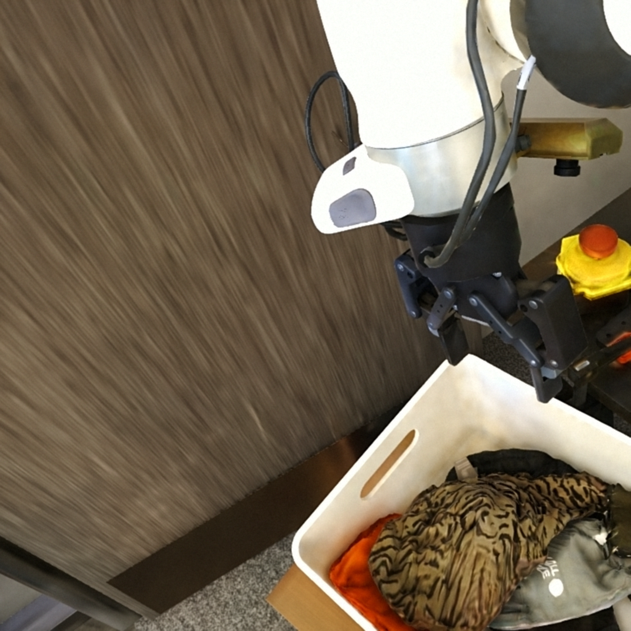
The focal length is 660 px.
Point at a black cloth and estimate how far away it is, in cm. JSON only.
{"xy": [513, 465], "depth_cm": 75.9}
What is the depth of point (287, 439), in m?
1.297
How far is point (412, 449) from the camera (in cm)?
75.7
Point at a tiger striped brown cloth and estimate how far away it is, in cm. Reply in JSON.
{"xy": [437, 545], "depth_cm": 68.8}
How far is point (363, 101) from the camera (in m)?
0.382
